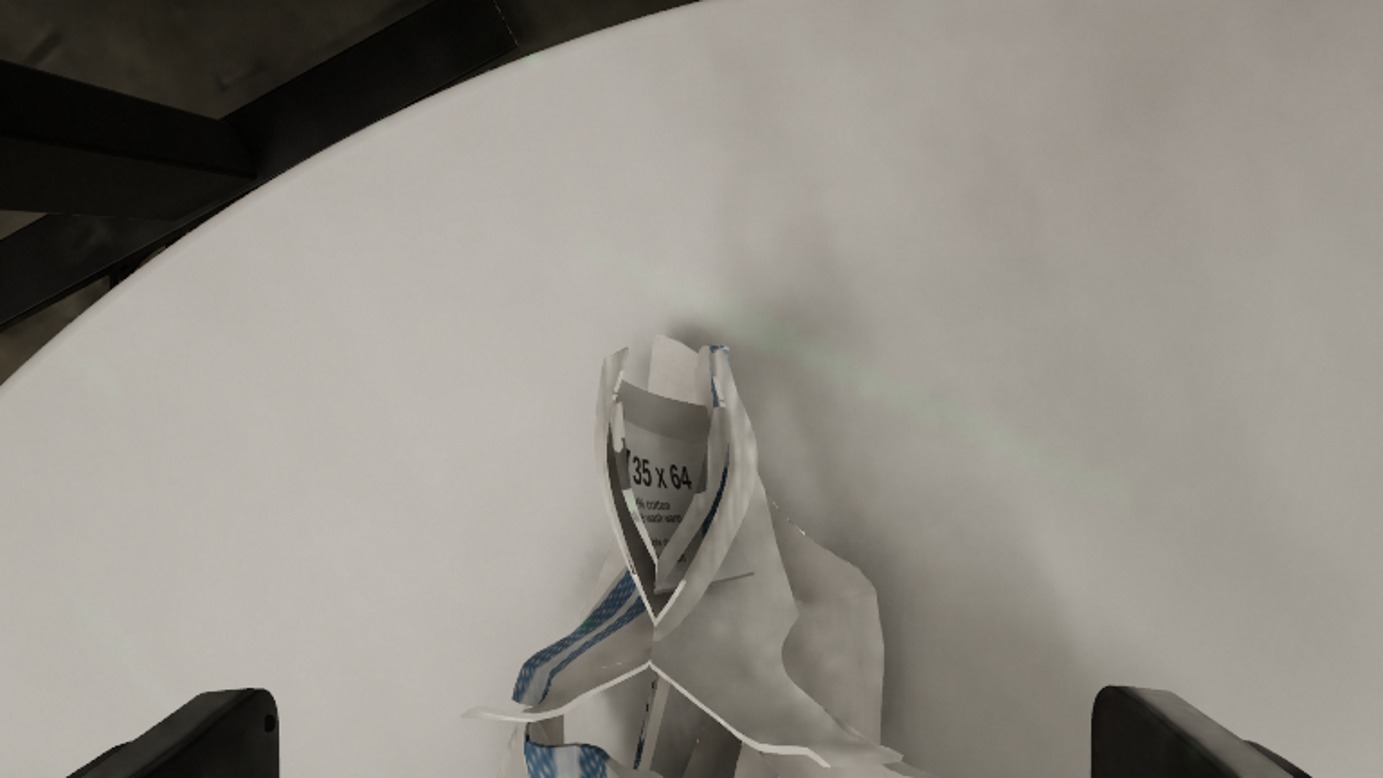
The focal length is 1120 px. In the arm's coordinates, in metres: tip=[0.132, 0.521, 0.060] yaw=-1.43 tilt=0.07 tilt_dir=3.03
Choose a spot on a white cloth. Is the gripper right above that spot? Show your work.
White cloth: pixel (685, 456)
Going straight down, the gripper lands at: (695, 527)
Gap right in the picture ≈ -0.002 m
Gap up in the picture ≈ 0.012 m
Picture right, in the arm's axes = (cos(yaw), sin(yaw)) = (cos(-1.43), sin(-1.43)) = (0.140, -0.990)
Picture up, in the arm's axes = (-sin(yaw), cos(yaw)) = (0.990, 0.140)
Move = gap right × picture right + gap up × picture up = -0.002 × (0.140, -0.990) + 0.012 × (0.990, 0.140) = (0.012, 0.004) m
New position = tip + move = (0.132, 0.521) + (0.012, 0.004) = (0.144, 0.525) m
Length of the move = √(0.012² + 0.004²) = 0.013 m
Lined up (within 0.02 m)? 0.013 < 0.02, so yes
